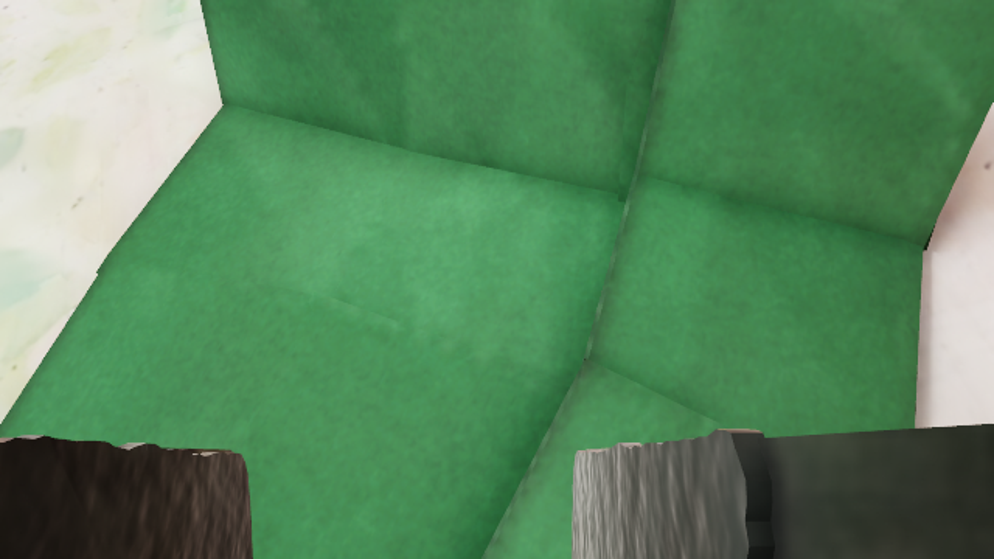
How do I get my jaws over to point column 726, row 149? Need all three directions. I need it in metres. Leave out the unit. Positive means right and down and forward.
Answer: 0.070, -0.034, 0.154
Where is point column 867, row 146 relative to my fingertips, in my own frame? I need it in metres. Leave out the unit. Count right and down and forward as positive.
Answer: 0.103, -0.035, 0.144
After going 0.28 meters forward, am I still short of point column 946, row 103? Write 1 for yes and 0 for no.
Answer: 0
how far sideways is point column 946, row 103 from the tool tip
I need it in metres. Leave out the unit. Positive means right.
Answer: 0.118
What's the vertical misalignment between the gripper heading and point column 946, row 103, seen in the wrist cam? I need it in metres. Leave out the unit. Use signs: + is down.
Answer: -0.045
